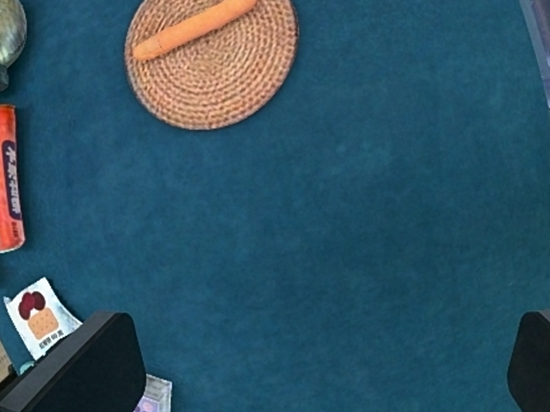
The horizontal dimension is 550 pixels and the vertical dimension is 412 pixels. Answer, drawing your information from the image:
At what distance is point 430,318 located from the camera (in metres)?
0.343

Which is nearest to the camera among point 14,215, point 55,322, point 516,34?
point 516,34

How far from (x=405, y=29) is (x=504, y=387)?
1.380ft

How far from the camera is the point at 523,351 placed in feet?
0.205

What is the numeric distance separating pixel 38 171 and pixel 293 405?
14.78 inches

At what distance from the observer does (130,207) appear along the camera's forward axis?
34.5 cm

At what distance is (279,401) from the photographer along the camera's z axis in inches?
14.59

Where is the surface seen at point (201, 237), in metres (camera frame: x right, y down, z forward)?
(-0.069, 0.029, 0.345)

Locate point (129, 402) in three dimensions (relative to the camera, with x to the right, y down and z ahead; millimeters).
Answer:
(-33, 42, 69)

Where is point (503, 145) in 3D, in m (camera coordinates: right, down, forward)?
(0.220, -0.061, 0.310)

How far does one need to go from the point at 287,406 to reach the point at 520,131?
0.382 meters

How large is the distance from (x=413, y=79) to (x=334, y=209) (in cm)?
14.0

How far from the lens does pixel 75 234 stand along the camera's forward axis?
35.5 cm

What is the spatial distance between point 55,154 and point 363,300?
34.8 centimetres

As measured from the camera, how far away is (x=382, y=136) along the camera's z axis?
1.044 feet

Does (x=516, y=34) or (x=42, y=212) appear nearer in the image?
(x=516, y=34)

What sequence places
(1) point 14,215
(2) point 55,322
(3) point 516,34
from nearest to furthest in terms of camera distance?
(3) point 516,34
(1) point 14,215
(2) point 55,322

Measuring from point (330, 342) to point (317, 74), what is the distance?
0.847 ft

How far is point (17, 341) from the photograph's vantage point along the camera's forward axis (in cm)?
38.8

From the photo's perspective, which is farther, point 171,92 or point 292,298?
point 292,298

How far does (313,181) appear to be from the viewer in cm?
32.9

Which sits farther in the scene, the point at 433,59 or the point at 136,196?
the point at 136,196

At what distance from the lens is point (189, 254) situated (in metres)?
0.349
